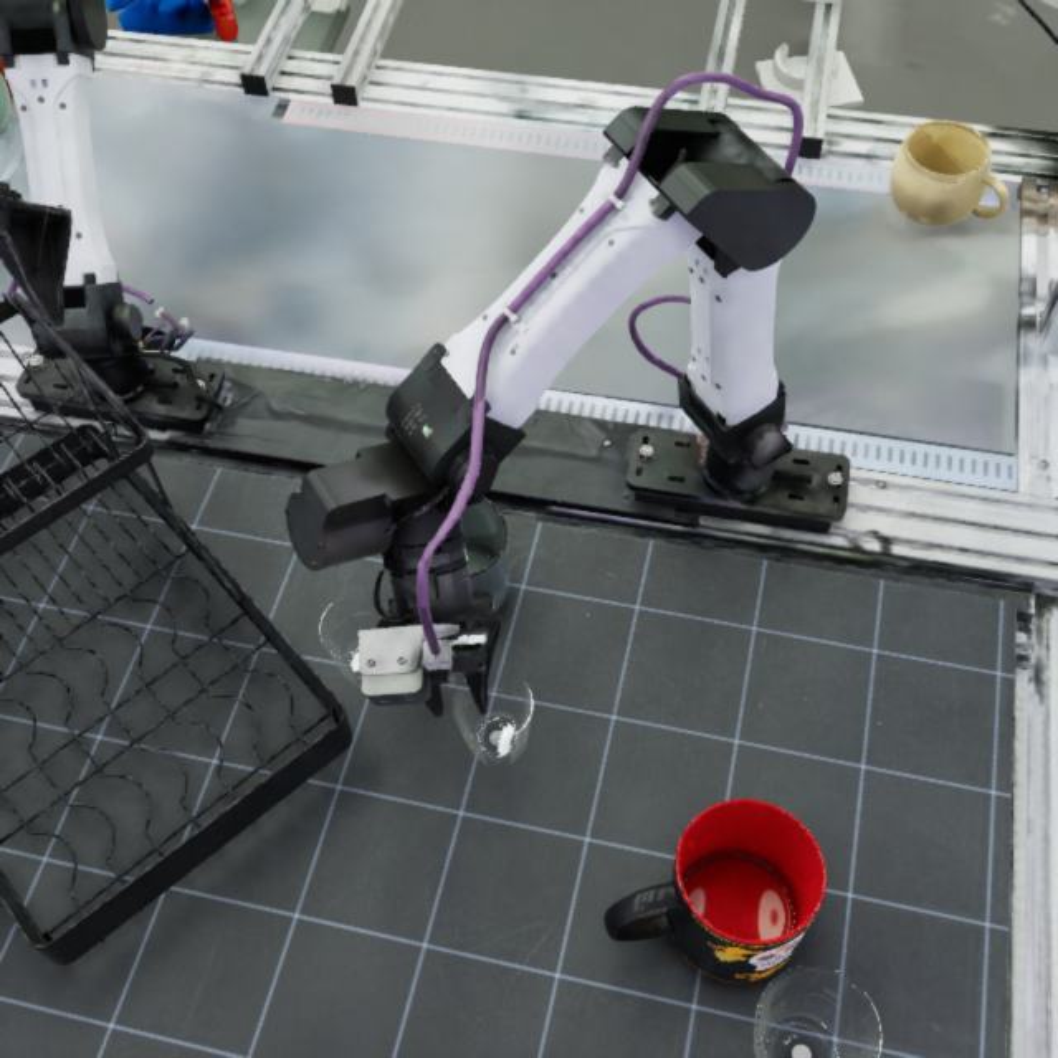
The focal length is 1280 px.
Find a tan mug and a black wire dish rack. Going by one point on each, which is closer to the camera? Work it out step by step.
Tan mug: pixel (931, 157), depth ≈ 138.9 cm
Black wire dish rack: pixel (164, 875), depth ≈ 96.5 cm
Comparison: 96.5 < 138.9
Answer: black wire dish rack
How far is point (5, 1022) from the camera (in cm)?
96.0
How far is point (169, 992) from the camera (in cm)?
96.8
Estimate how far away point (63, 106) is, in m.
1.094
